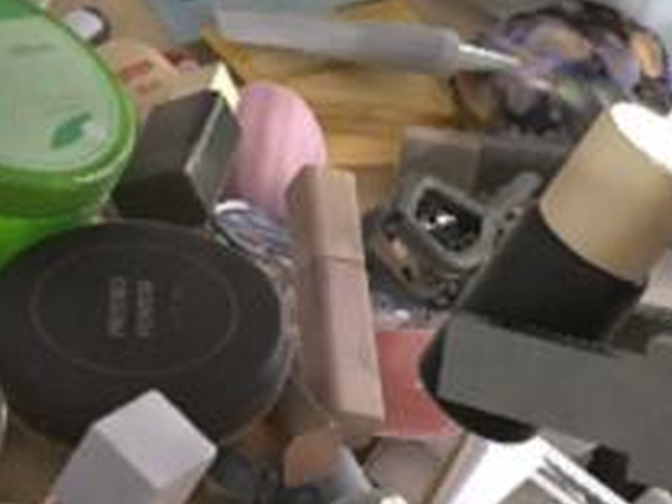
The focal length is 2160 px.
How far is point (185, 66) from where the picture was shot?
762 millimetres

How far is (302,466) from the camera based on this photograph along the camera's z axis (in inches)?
24.89

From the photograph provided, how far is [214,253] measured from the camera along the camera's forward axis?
0.656 m

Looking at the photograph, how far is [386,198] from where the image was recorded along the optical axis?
81.1 cm

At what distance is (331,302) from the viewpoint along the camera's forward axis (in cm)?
66.5

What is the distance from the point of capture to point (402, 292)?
69.9 centimetres

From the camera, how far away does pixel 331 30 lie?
32.00 inches

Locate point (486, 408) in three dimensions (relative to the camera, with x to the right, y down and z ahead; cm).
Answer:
(2.7, 2.9, 40.0)

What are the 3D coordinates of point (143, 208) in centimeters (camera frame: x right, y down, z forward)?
(-6.1, -1.4, 68.6)

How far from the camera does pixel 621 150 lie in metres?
0.390

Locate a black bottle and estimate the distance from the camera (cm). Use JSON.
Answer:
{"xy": [518, 295], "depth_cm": 40.2}
